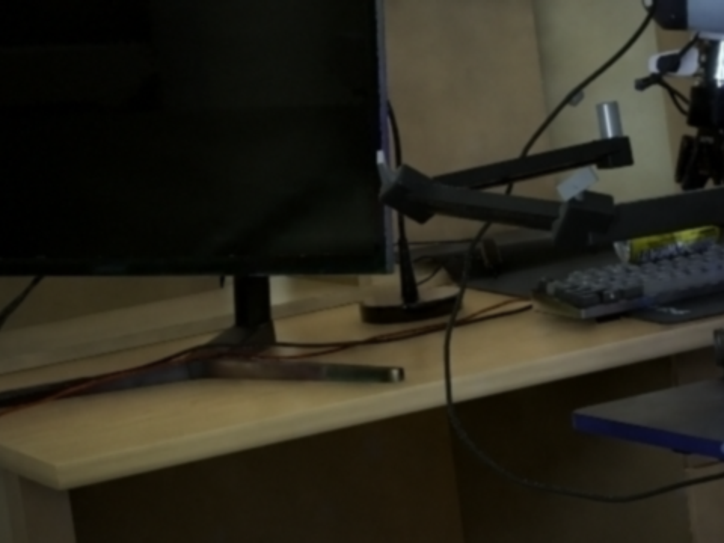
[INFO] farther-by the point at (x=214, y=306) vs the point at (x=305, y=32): 0.67m
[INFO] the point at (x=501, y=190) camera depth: 3.69m
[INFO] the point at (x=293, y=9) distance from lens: 2.70m
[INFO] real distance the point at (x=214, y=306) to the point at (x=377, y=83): 0.79m
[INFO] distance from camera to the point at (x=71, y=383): 2.93m
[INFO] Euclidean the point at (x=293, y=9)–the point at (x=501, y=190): 1.03m
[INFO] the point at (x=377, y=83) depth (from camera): 2.63m
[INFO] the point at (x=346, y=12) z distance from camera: 2.66m
